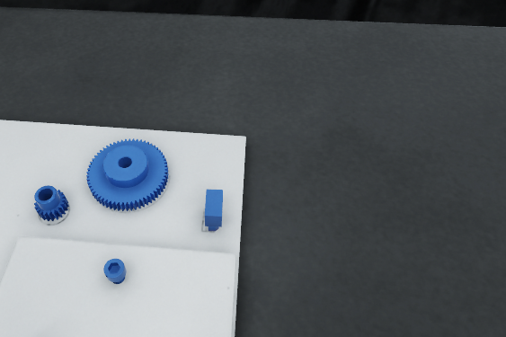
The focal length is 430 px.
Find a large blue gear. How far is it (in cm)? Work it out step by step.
Position in the image: (132, 165)
Endpoints: (91, 193), (164, 157)
Span in pixels = √((164 - 91)² + (193 - 157)²) = 81 px
Physical span ≈ 6.1 cm
Distance = focal length · physical span / span in pixels = 430 · 6.1 / 81 = 32.4 cm
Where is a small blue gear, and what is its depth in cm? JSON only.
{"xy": [51, 208], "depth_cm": 31.0}
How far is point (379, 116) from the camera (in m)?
0.388
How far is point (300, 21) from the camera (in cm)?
47.4
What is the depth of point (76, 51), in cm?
44.3
